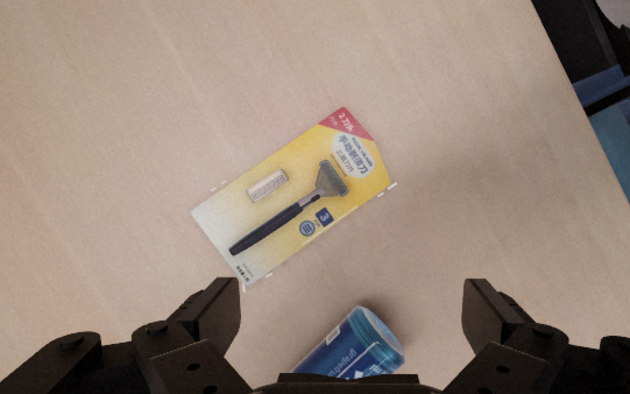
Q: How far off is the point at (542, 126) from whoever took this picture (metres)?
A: 0.374
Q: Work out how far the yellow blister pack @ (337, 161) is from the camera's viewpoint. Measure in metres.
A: 0.377
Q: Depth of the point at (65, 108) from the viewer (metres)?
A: 0.385
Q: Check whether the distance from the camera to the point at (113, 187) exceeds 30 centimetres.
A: yes
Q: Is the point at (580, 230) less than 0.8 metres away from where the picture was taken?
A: yes
